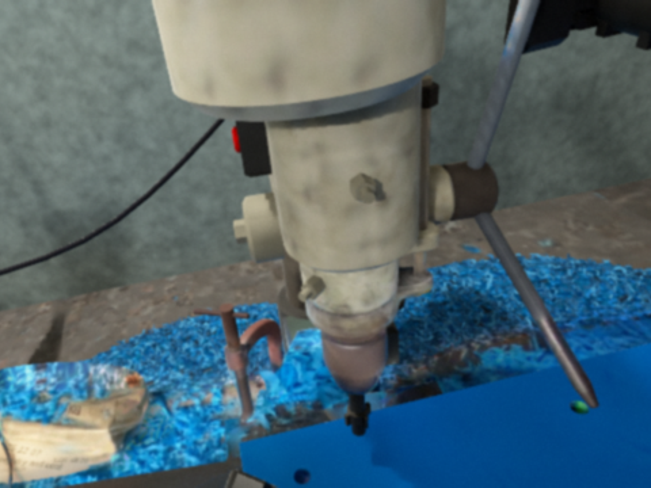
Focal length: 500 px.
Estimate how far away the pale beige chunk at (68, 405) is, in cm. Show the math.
Actual size ≈ 27.2 cm
Edge pixels: (58, 362), (85, 470)
Size in pixels = √((85 - 58)² + (470 - 362)²) = 111 px
Distance = focal length × actual size / size in pixels = 500 × 27.2 / 111 = 122.5 cm
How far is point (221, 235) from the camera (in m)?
1.880
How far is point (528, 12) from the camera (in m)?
0.357
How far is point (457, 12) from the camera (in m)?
1.610
